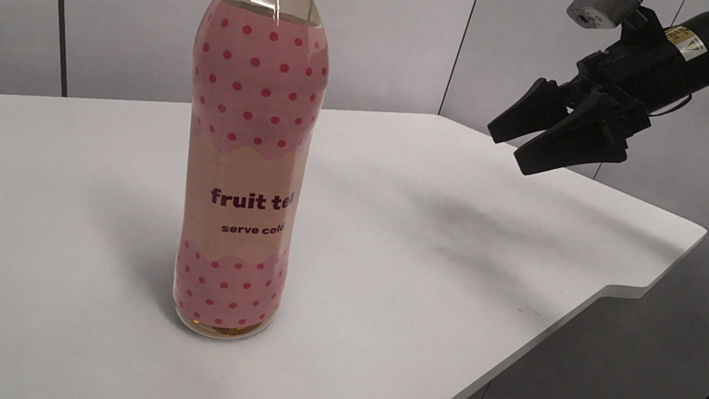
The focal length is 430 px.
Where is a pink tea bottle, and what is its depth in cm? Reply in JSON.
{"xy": [262, 81], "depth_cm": 18.3}
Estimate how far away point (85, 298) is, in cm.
25.1
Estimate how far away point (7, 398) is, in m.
0.19
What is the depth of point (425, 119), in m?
0.99
